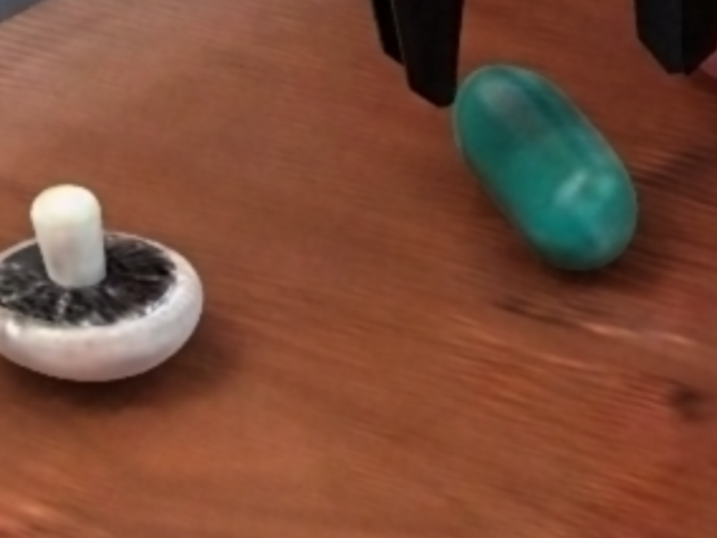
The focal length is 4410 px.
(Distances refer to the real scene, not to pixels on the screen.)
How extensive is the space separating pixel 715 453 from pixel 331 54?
0.204 m

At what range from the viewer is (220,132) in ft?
3.283

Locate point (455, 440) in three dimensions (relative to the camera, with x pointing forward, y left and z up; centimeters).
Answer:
(87.5, -1.9, -3.4)

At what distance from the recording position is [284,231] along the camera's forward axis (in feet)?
3.138

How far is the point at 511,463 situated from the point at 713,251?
0.103 meters

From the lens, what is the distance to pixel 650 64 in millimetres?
1035

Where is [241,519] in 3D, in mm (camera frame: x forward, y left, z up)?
(847, 23, -48)

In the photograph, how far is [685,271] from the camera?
0.940 m

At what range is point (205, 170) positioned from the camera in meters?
0.983

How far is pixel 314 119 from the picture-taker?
1007 millimetres

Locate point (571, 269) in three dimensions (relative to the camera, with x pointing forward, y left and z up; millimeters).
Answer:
(934, -45, 0)

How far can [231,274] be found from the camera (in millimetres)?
938

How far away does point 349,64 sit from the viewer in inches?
40.72

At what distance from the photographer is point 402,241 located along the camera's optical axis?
0.952 m
